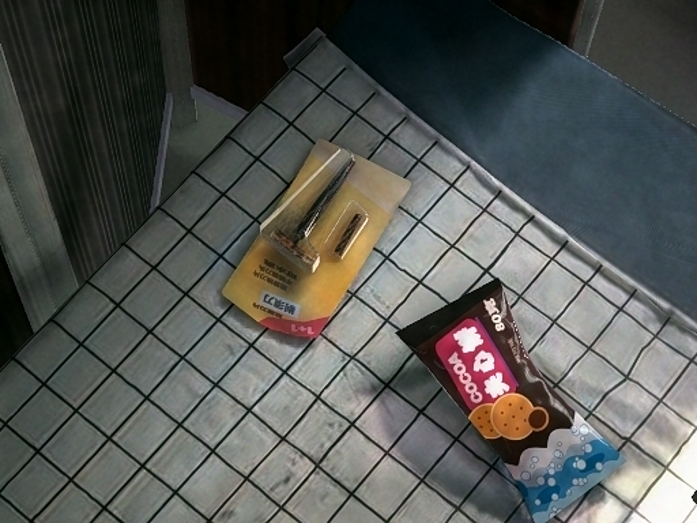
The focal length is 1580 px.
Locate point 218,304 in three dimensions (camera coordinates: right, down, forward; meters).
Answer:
(-0.115, 0.038, 1.404)

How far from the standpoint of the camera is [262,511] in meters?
1.33

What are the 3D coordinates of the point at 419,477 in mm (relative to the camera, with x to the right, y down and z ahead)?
(61, 183, 1344)

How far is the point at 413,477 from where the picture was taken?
4.407 feet

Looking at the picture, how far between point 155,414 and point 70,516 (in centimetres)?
11.3

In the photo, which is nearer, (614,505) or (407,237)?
(614,505)

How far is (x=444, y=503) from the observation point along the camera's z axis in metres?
1.33

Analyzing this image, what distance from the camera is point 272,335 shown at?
1.39m

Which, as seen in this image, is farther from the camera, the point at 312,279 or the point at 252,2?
the point at 252,2

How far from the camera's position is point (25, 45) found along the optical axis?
130.9 cm

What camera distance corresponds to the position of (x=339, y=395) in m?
1.37

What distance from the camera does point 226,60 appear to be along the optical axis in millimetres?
2128

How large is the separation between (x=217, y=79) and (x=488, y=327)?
3.114 ft

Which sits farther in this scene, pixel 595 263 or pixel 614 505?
pixel 595 263

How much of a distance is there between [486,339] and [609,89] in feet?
1.04

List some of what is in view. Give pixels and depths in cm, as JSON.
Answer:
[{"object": "yellow carded tool package", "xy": [316, 259], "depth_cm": 140.2}]

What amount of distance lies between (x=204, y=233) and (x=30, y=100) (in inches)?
7.78

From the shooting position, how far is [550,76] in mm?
1514
